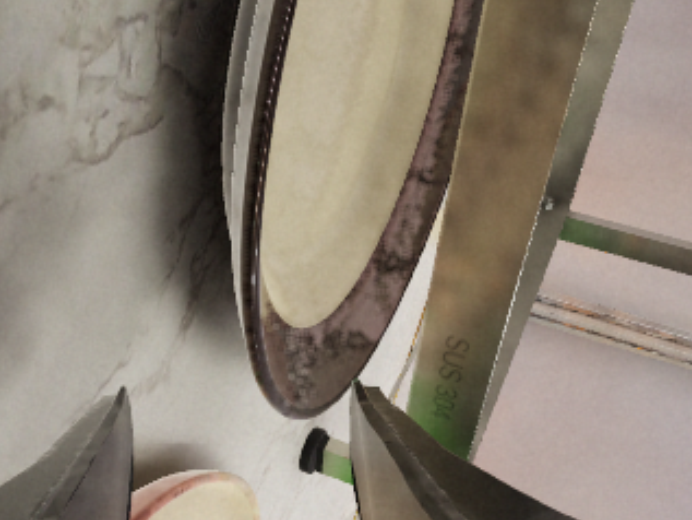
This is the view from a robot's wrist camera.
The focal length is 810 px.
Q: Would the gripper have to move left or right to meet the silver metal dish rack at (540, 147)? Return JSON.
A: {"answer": "right"}
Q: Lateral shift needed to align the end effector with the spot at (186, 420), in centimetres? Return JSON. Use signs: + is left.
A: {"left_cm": 1.6}
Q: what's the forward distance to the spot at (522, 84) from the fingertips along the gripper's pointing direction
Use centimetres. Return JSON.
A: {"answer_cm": 12.1}
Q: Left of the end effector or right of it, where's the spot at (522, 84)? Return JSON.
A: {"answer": "right"}
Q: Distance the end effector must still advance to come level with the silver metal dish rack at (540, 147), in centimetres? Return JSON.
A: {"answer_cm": 11.3}
